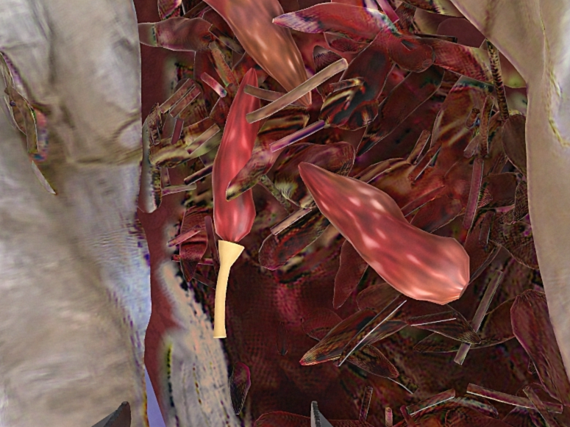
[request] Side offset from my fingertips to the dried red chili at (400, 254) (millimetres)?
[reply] From here, 50 millimetres to the right.
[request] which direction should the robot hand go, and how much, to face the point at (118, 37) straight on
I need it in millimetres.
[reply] That's 55 millimetres to the left and 67 millimetres up.
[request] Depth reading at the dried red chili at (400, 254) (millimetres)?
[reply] It's about 215 millimetres away.
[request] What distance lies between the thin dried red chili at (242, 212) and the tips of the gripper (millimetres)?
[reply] Approximately 146 millimetres.
